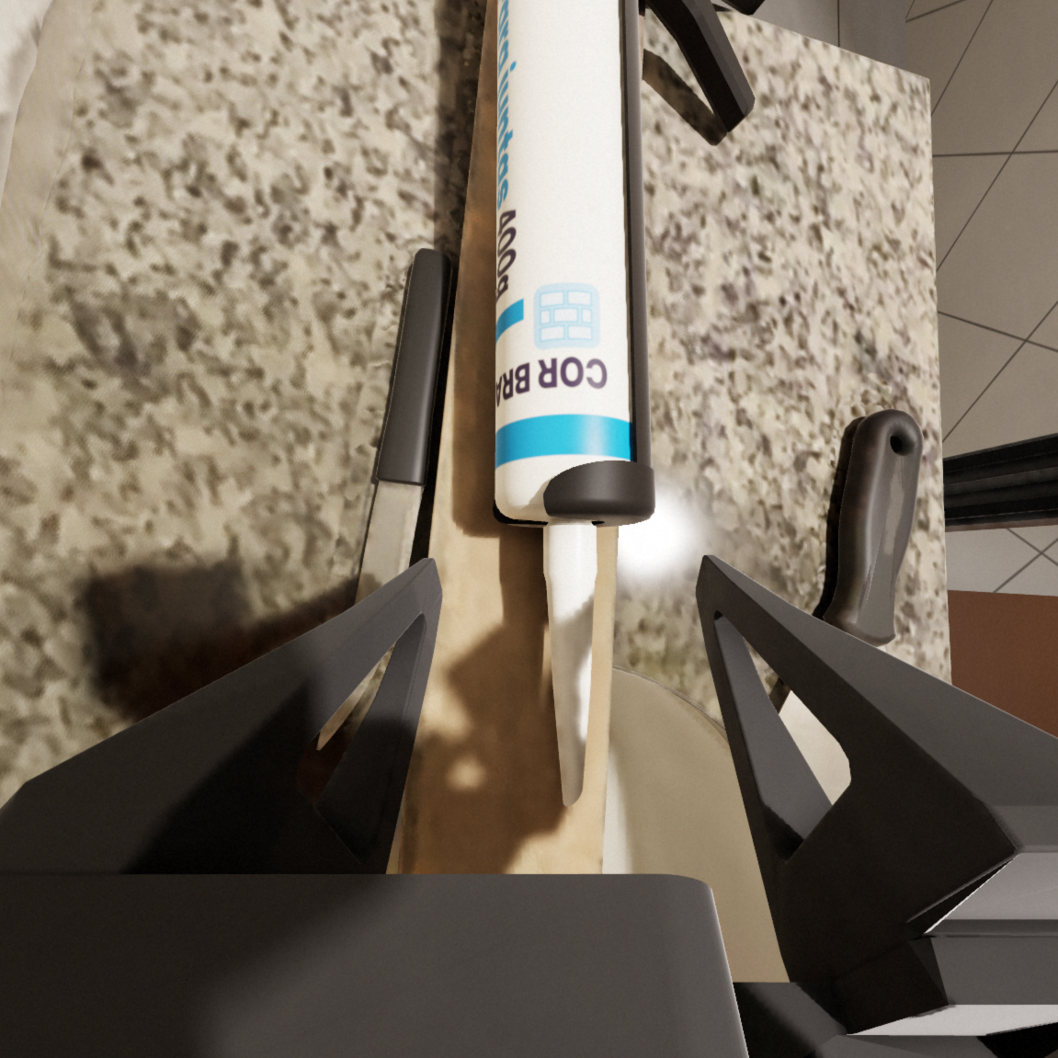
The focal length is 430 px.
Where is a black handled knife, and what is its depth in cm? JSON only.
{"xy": [385, 555], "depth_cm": 16.4}
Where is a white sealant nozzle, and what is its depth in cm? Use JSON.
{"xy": [569, 662], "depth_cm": 12.6}
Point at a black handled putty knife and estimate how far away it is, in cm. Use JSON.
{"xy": [886, 485], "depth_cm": 20.1}
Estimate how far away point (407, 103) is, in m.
0.191
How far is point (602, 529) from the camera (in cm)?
16.5
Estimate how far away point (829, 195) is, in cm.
23.4
